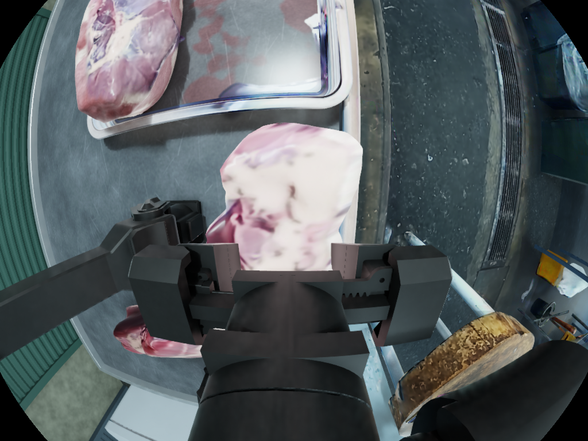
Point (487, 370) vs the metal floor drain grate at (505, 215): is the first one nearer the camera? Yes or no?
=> yes
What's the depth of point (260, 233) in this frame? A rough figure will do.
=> ~0.17 m
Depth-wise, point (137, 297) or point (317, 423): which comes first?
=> point (317, 423)
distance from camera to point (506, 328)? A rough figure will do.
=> ~0.35 m
